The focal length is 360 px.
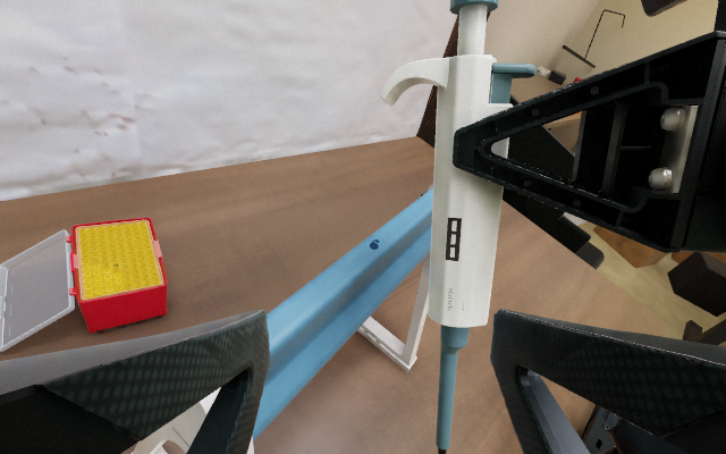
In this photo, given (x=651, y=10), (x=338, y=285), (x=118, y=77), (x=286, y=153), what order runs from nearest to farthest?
(x=651, y=10), (x=338, y=285), (x=118, y=77), (x=286, y=153)

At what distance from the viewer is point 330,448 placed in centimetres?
40.0

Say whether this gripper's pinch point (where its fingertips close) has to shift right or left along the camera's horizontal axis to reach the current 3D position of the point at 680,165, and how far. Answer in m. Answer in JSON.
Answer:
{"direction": "right", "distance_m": 0.096}

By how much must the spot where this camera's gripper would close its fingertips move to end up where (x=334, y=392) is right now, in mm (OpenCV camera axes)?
(-41, 181, 358)

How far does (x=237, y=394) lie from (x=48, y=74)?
586 mm

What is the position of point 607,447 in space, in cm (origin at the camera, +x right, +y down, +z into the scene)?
(32.4, 29.2, 47.2)

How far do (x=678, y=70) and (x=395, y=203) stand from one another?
2.266 ft

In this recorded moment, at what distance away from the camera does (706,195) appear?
11.3 cm

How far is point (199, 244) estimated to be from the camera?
1.806 feet

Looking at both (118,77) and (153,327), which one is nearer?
(153,327)

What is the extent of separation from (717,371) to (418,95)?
1117 millimetres

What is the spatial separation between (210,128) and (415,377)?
555 millimetres

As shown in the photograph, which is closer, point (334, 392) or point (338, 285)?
point (338, 285)

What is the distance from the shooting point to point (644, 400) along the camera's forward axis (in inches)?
1.70

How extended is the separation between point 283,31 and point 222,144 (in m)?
0.24

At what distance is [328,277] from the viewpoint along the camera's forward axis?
222 millimetres

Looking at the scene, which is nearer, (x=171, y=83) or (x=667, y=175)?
(x=667, y=175)

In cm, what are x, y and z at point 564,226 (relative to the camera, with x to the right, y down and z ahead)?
(64.8, -0.2, 114.7)

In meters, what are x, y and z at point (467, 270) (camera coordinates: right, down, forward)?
(0.047, 0.020, 0.161)

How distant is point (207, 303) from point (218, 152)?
34.5cm

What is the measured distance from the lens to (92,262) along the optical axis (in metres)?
0.41

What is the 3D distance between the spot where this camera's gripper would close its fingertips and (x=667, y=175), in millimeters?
107

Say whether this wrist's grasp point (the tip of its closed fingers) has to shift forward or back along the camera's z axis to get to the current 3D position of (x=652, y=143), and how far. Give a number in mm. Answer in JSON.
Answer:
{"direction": "forward", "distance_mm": 37}

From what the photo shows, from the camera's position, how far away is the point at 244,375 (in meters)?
0.07

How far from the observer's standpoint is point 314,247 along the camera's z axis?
0.62 metres

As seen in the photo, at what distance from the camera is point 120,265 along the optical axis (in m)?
0.42

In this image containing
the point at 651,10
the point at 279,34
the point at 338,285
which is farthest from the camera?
the point at 279,34
